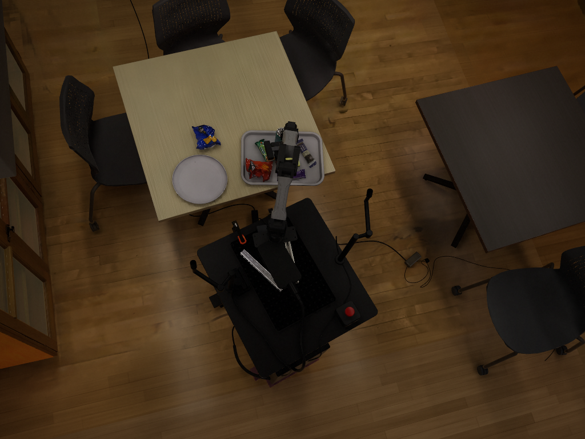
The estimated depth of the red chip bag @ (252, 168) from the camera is 2.66 m.
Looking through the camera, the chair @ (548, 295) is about 3.02 m away.
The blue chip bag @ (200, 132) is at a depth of 2.75 m.
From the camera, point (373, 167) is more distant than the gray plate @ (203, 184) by 0.96 m.
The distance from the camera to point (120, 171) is 2.99 m.
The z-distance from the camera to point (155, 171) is 2.69 m.
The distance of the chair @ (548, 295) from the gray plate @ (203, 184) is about 1.96 m.
